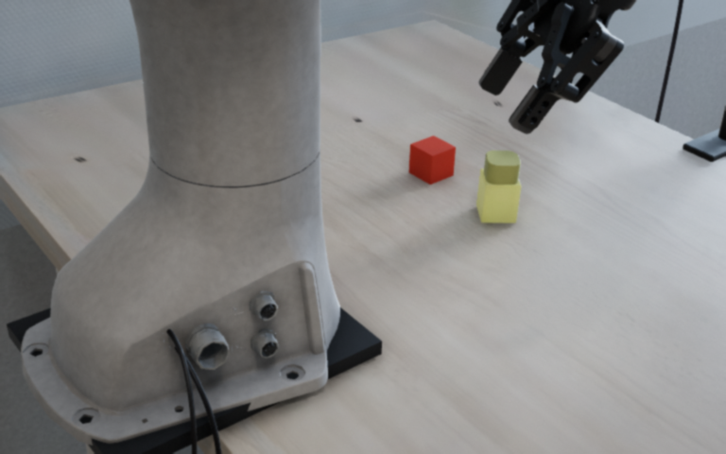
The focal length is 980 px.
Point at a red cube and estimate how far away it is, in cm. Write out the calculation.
Position in the image: (424, 165)
Edge pixels: (409, 158), (454, 161)
Size in pixels = sqrt((454 - 409)^2 + (161 - 158)^2) = 45 px
True size: about 4.2 cm
Depth = focal length * true size / size in pixels = 980 * 4.2 / 45 = 91.5 cm
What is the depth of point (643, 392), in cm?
66.5
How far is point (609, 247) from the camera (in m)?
0.820
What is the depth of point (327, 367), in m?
0.660
